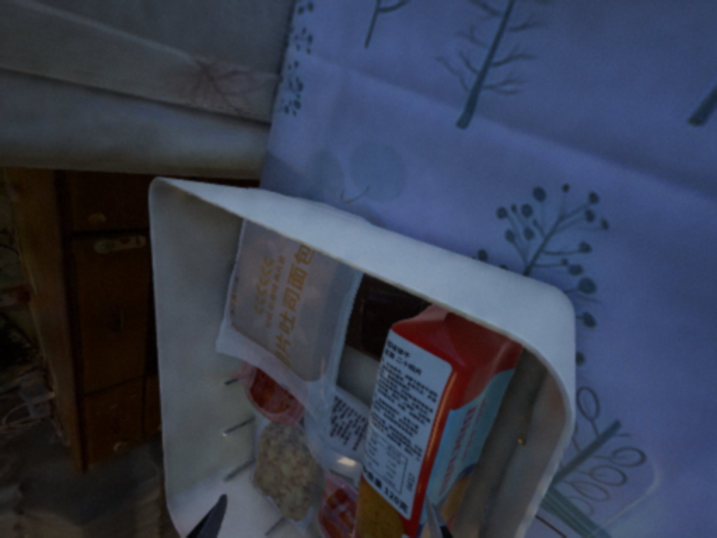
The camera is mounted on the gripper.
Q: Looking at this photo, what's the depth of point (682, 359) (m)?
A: About 0.129 m
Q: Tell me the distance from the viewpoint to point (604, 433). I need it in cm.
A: About 15.0 cm
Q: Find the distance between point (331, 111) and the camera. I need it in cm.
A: About 22.1 cm
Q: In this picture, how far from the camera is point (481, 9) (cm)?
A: About 15.4 cm
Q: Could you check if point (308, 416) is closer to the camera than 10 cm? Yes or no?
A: No
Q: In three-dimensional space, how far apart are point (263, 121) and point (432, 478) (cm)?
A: About 26.3 cm
